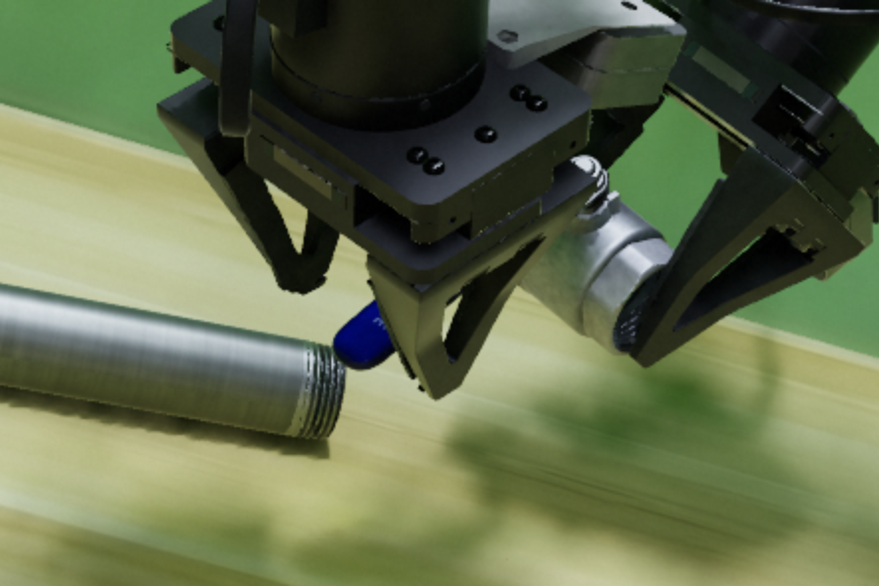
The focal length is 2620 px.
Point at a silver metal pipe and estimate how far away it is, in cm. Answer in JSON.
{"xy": [131, 346], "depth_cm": 83.0}
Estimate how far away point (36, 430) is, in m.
0.818
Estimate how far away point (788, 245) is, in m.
0.849
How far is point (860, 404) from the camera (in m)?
1.039
